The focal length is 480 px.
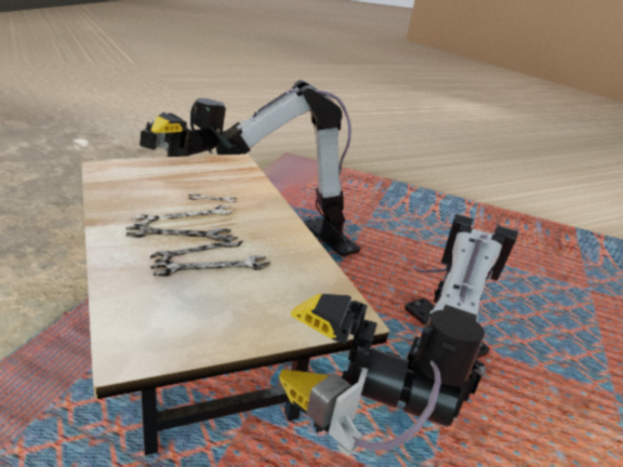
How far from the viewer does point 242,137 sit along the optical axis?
3.880 ft

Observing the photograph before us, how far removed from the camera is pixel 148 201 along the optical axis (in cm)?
87.6

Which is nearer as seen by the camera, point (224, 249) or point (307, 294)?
point (307, 294)

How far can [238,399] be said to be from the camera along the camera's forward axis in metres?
0.783

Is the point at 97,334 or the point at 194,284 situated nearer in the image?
the point at 97,334

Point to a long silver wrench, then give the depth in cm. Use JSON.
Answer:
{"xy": [143, 230], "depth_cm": 77.3}

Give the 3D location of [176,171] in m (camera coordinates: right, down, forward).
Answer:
(-0.286, -0.132, 1.009)

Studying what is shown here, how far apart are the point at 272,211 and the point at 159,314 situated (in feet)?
1.147

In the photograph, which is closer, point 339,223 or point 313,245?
point 313,245

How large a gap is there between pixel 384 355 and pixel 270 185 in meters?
0.530

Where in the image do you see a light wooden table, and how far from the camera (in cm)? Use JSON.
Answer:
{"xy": [157, 329], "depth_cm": 59.1}

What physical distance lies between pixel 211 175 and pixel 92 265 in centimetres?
38.5

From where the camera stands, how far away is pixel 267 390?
0.808 m

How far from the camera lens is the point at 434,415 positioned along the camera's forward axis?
1.774 ft

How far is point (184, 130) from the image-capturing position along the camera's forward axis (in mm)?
1066

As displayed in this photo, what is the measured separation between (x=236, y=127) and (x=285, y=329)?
28.23 inches

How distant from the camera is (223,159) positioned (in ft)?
3.605

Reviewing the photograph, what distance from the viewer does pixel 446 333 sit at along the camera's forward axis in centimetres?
50.6

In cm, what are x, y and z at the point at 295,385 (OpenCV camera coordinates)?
(-2.0, 19.1, 60.6)
